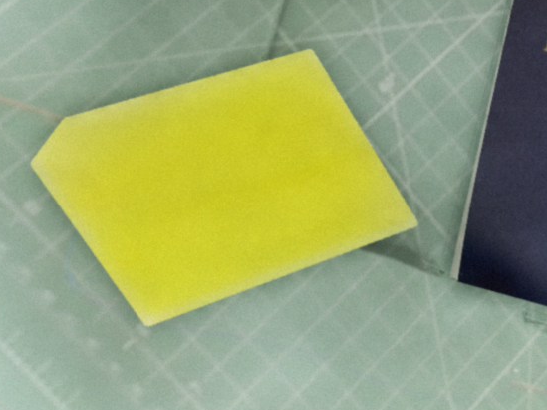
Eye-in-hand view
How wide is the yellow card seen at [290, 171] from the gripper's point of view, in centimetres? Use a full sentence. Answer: The width of the yellow card seen at [290, 171] is 7.0 cm.
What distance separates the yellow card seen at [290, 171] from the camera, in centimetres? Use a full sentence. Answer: The depth of the yellow card seen at [290, 171] is 14.1 cm.
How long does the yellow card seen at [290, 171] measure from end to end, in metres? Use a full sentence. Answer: From one end to the other, the yellow card seen at [290, 171] is roughly 0.098 m.
